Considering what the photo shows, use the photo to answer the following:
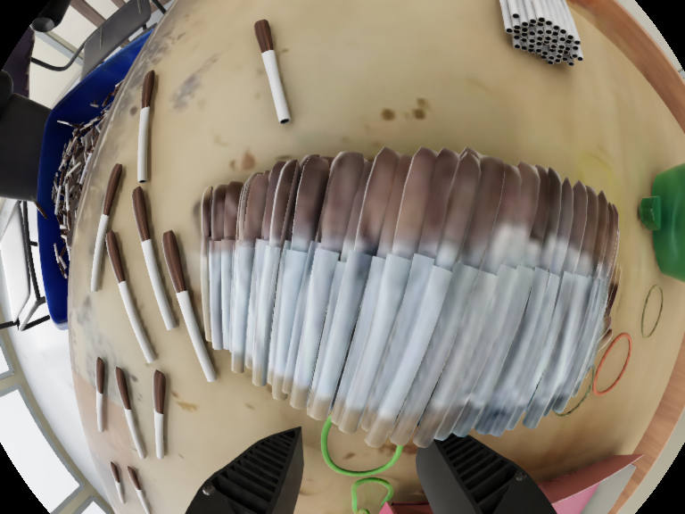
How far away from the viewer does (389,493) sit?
10.1 cm

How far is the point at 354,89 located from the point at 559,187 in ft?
0.283

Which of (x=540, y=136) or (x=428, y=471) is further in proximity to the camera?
(x=540, y=136)

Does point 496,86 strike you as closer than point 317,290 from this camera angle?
No

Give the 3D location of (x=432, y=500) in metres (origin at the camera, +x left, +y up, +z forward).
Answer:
(-0.033, -0.090, 0.066)

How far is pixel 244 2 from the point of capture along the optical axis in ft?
0.306

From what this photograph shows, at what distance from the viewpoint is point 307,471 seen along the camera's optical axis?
103 mm

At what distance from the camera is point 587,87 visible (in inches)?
3.73

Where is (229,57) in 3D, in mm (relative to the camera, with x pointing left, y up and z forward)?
(54, 96, 96)

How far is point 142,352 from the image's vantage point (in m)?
0.101

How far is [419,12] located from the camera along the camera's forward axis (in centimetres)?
9.4

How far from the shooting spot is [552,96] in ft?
0.314

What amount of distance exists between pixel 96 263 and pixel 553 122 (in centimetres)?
24.4

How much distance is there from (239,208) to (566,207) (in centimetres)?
10.0

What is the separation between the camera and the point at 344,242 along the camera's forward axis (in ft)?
0.201

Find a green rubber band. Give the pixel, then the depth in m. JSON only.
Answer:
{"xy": [325, 436], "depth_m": 0.099}

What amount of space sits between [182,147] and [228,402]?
11.6 cm

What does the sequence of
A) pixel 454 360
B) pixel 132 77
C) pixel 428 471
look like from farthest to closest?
pixel 132 77, pixel 428 471, pixel 454 360
